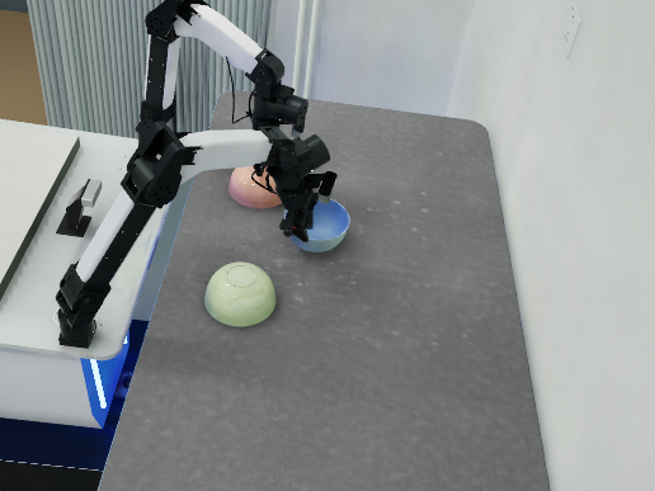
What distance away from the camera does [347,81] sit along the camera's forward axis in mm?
2823

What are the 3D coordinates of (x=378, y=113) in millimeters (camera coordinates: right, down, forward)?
(146, -375, 2093)

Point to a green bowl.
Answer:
[230,302]

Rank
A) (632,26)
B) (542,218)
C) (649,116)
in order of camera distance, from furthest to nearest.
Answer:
(542,218) > (632,26) > (649,116)

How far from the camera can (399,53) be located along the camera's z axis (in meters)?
2.73

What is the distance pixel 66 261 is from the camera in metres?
1.55

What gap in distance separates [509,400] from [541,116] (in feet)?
2.08

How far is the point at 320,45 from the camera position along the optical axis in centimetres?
272.2

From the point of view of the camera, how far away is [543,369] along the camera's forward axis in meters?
1.42

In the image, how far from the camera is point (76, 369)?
170.9 cm

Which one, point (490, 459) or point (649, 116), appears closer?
point (649, 116)

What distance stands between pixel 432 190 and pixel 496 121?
340mm

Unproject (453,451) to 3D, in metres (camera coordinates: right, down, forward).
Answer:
(0.228, 0.372, 1.336)

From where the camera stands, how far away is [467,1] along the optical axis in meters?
2.57

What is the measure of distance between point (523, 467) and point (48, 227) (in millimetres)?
1099

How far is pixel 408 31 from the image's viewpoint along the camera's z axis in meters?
2.66

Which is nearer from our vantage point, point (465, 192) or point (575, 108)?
point (575, 108)

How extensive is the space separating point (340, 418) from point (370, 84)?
1744 millimetres
